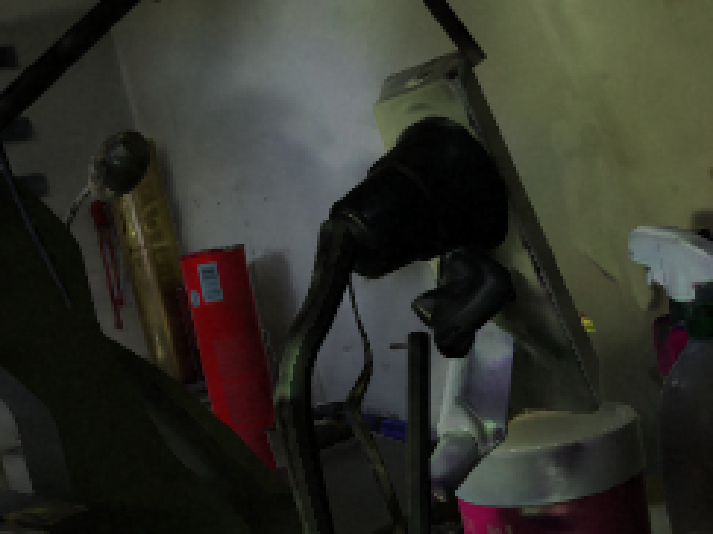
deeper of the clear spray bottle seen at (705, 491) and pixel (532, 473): the clear spray bottle seen at (705, 491)
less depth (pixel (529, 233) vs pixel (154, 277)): pixel (529, 233)
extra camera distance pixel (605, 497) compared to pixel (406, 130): 16.2 centimeters
